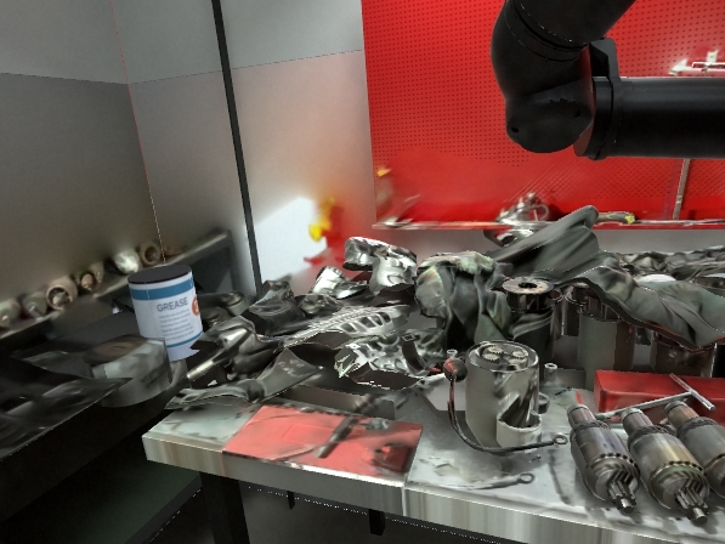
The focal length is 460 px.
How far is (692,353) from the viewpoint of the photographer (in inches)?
24.42

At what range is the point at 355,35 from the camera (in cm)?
115.7

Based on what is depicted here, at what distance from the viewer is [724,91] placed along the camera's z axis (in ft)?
1.35

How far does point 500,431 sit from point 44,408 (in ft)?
2.56

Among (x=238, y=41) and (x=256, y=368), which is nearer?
(x=256, y=368)

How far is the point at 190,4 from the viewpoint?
129.3cm

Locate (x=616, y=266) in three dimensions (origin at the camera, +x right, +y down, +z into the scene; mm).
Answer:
(371, -8, 668)

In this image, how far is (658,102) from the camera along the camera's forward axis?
0.42 metres

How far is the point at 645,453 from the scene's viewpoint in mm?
487

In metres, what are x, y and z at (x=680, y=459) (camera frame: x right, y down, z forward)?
(0.321, 0.189, 0.459)

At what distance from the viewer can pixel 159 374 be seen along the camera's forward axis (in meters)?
0.97

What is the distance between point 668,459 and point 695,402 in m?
0.17

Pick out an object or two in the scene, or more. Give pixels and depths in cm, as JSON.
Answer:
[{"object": "grey green cloth rag", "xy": [560, 255], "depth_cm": 73.8}, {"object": "grey planetary gear housing", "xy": [510, 389], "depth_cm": 52.2}, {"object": "red plate", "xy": [327, 438], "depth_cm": 62.2}, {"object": "starter armature", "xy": [609, 471], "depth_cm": 46.6}]

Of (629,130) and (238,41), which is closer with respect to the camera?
(629,130)

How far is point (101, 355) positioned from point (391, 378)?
65.7 centimetres

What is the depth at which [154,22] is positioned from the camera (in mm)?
1349

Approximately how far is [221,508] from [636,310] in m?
0.69

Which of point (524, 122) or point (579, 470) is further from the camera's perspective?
point (579, 470)
